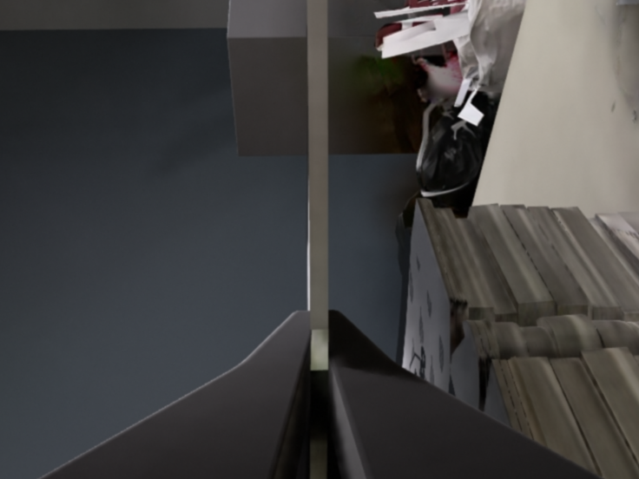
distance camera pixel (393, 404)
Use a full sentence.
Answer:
Seen from the camera, pixel (393, 404) lies at a depth of 0.065 metres.
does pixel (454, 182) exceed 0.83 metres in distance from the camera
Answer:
Yes.
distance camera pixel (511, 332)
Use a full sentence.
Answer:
The estimated depth of pixel (511, 332) from the camera is 0.240 metres.
